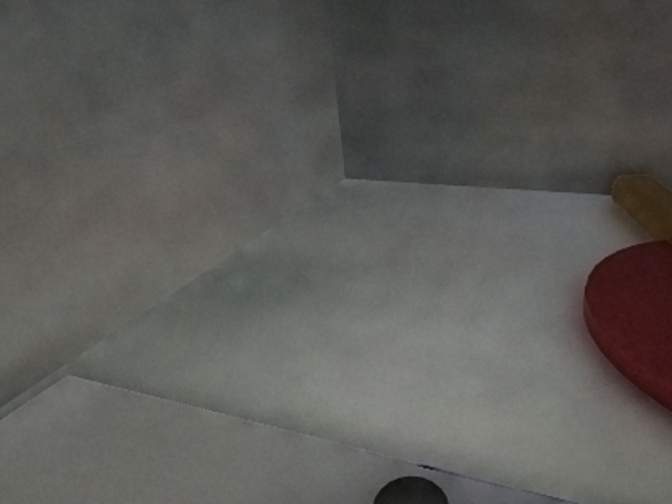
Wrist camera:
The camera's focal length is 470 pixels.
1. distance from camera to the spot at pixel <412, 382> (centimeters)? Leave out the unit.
16.9
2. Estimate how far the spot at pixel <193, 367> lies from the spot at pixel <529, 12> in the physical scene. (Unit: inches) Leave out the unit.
11.9
